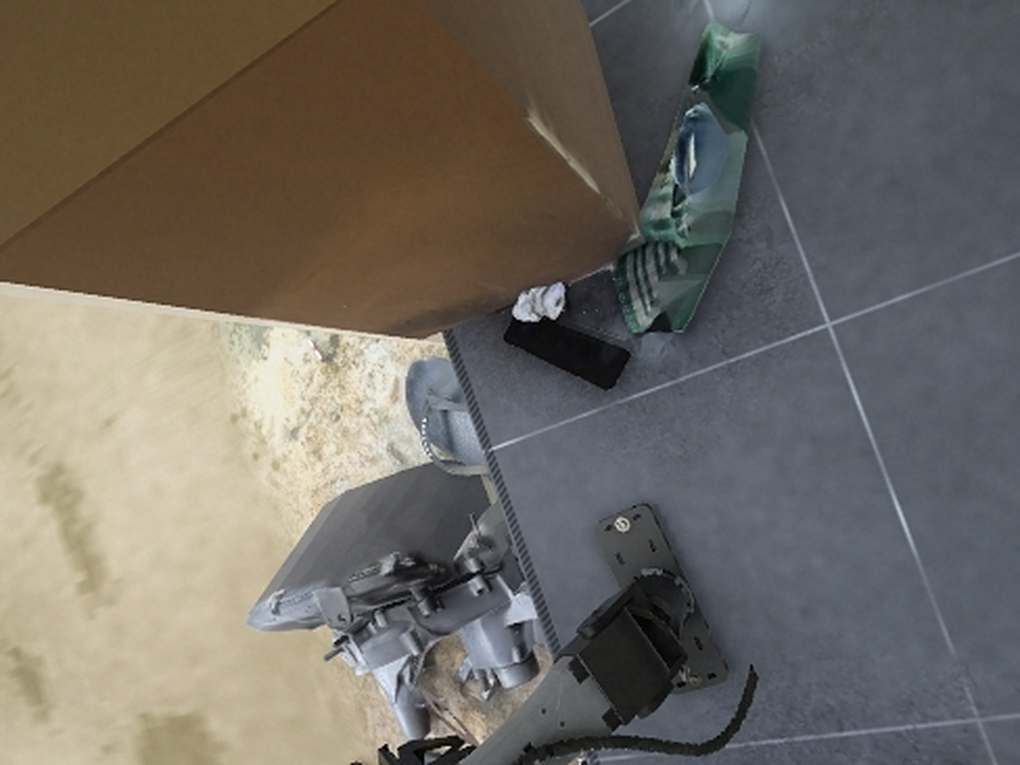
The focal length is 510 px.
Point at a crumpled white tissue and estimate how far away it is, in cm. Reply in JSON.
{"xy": [550, 306], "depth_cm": 54.5}
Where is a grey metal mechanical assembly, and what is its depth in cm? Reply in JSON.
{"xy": [437, 575], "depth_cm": 62.4}
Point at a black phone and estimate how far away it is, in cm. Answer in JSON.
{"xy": [596, 362], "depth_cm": 54.9}
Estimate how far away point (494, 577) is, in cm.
65.6
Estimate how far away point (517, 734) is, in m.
0.382
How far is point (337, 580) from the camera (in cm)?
56.2
